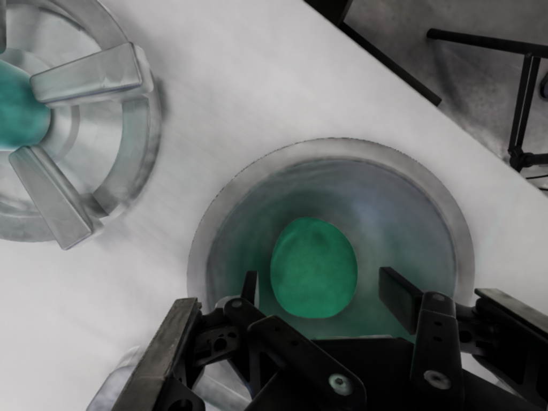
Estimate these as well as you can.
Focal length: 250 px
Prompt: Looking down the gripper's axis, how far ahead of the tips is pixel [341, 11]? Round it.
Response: 28 cm

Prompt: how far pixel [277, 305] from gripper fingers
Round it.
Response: 5 cm

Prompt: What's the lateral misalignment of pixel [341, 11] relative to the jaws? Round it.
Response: Right: 8 cm

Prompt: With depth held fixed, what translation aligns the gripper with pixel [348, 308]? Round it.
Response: Right: 3 cm, down: 4 cm

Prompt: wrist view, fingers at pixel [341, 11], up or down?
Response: Up

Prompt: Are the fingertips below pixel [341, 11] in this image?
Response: Yes

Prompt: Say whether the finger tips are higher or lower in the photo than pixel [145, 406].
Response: Higher

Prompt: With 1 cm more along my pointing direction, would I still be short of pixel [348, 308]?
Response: Yes

